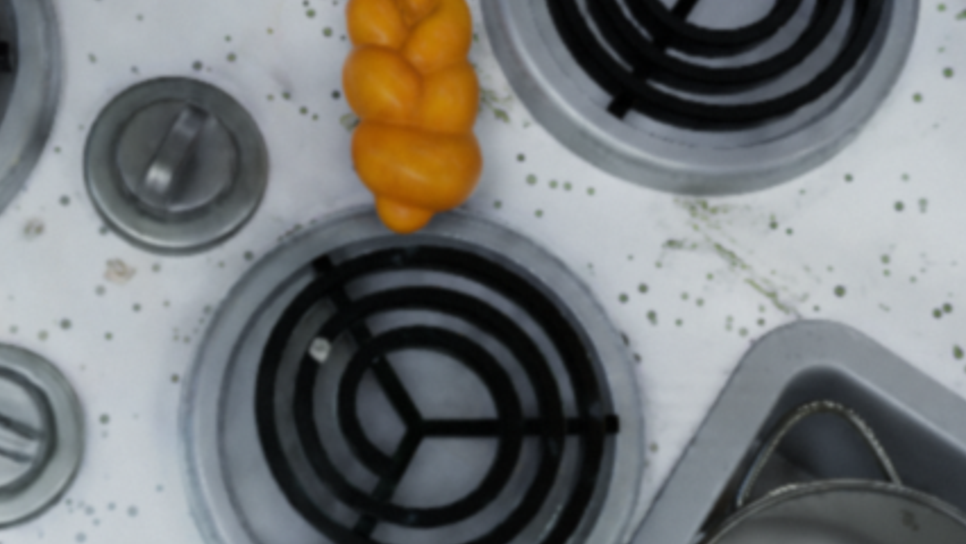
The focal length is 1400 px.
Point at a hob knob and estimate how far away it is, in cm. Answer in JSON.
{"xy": [164, 148], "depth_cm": 39.2}
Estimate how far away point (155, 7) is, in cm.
41.9
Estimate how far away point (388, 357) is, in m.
0.404
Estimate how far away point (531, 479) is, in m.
0.395
